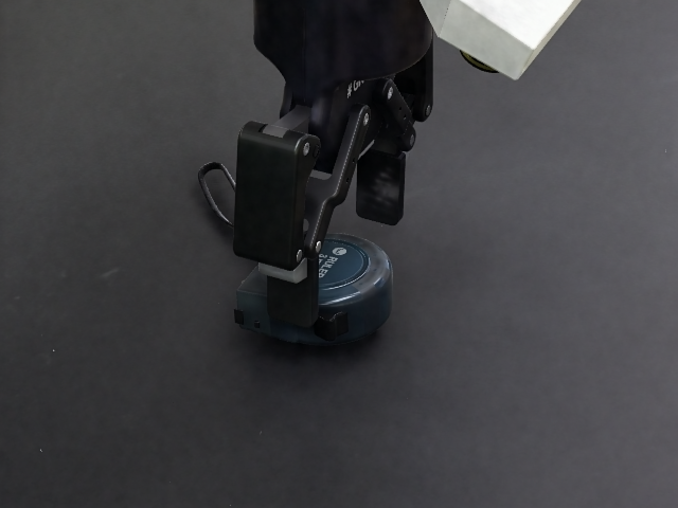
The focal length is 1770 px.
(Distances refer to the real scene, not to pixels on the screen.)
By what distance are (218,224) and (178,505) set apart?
20.7cm

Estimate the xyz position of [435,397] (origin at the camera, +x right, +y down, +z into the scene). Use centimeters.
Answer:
(4.3, 6.3, 78.3)

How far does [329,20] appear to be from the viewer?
0.700 meters

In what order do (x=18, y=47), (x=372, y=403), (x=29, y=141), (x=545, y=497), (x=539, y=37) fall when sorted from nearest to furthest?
(x=539, y=37) < (x=545, y=497) < (x=372, y=403) < (x=29, y=141) < (x=18, y=47)

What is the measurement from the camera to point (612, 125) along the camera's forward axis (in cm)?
98.5

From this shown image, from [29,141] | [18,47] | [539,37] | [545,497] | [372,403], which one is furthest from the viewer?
[18,47]

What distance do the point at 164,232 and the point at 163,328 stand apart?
0.263 feet

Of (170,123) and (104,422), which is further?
(170,123)

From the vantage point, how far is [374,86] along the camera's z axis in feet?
2.499

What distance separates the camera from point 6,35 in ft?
3.452

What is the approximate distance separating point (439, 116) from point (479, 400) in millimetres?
249

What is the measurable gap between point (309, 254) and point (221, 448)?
0.091m

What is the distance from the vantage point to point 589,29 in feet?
3.547

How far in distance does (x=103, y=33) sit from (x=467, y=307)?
336 millimetres

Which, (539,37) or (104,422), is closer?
(539,37)

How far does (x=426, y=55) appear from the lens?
80.8 cm

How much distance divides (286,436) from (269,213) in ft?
0.345

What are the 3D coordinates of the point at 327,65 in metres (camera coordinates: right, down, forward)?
(-0.004, -0.076, 0.711)

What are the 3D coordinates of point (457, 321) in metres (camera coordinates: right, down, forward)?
(0.055, 0.032, 0.830)

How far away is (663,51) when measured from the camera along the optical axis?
1060 mm

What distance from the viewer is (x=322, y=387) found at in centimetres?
78.6

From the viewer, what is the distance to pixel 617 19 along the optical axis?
1.093 m

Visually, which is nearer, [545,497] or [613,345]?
[545,497]
